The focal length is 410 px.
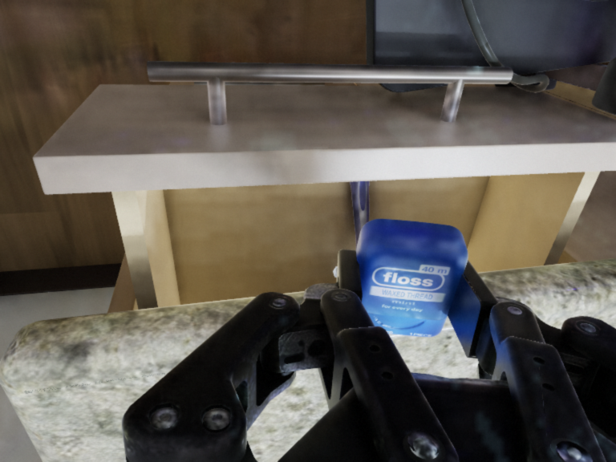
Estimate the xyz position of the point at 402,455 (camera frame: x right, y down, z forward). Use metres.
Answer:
(0.016, 0.037, 0.068)

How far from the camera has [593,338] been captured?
0.111 meters

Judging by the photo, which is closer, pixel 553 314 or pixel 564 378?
pixel 564 378

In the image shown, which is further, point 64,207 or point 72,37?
point 64,207

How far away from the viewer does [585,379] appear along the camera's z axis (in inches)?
4.51

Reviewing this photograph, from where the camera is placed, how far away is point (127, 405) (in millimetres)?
207

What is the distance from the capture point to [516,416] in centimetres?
8.4

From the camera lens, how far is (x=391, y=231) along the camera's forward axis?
5.81 inches

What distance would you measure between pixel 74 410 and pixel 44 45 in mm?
892

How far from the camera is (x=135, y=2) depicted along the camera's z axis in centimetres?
82.6

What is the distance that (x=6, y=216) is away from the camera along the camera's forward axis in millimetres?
1008

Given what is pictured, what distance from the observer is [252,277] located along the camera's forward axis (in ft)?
1.245

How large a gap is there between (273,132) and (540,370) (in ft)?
0.549

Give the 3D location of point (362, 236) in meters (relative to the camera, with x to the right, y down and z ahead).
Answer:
(0.020, 0.002, 0.152)

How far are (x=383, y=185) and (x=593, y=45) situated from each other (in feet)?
0.566

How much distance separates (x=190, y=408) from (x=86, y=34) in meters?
0.975

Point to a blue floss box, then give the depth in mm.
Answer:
(411, 271), 148 mm

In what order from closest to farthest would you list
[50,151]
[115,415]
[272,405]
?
[50,151] < [115,415] < [272,405]
